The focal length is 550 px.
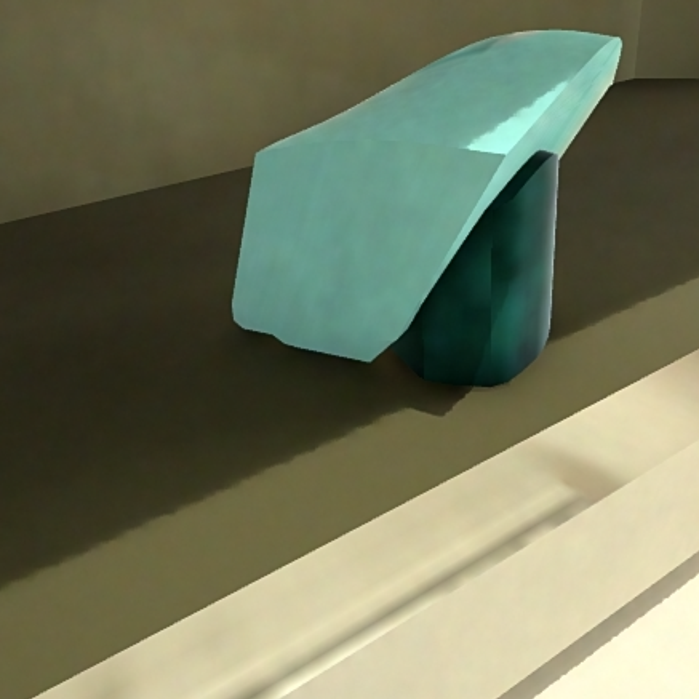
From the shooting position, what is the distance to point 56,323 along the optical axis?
0.333 m

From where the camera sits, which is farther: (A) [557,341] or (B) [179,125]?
(B) [179,125]

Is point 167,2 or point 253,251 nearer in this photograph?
point 253,251

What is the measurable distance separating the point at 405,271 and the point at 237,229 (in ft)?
0.922

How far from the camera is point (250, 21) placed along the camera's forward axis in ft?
1.959

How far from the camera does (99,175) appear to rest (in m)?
0.578

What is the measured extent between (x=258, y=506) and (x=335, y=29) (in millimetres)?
655

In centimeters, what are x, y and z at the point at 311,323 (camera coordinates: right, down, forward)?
(-2.0, -1.4, 27.7)

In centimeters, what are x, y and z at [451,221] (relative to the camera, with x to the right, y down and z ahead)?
(3.5, -4.7, 19.9)

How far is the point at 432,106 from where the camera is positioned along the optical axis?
0.192m

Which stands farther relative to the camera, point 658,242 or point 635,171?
point 635,171

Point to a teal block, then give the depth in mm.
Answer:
[391,205], 205 mm

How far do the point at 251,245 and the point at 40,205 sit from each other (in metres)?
0.439

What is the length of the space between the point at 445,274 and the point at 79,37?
1.691 ft

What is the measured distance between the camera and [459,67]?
20.1 cm

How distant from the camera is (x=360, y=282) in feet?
0.782

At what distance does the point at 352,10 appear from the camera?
2.183ft

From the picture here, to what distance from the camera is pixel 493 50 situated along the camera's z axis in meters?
0.202
